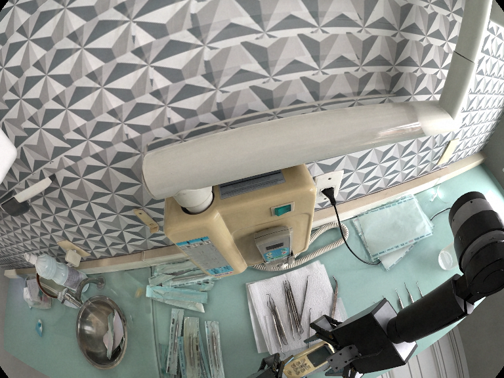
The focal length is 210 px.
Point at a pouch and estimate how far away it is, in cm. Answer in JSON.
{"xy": [178, 314], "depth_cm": 53.0}
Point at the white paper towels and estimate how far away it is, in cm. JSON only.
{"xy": [317, 298], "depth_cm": 50.9}
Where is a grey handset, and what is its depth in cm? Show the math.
Pixel: (279, 247)
Edges: (259, 251), (290, 243)
Span in the image = sqrt((290 - 259)^2 + (251 - 243)^2) = 32 px
Physical span: about 5.8 cm
Distance from the camera = focal length * physical span / span in the image = 210 * 5.8 / 32 = 38.1 cm
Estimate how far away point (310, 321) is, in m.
0.47
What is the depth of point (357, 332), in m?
0.21
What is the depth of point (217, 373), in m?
0.41
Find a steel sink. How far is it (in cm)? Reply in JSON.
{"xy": [98, 315], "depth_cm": 59.9}
